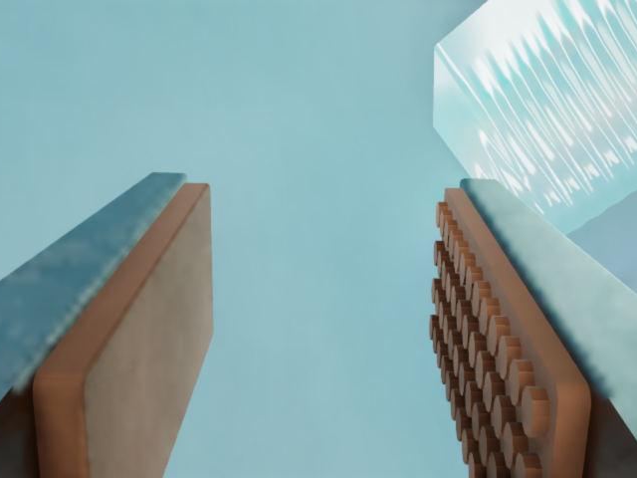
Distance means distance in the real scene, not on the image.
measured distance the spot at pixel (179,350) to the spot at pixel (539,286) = 3.6 centimeters
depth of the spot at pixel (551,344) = 5.5 centimeters
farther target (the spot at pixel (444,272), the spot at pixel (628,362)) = the spot at pixel (444,272)
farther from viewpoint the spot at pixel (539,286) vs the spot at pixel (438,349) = the spot at pixel (438,349)
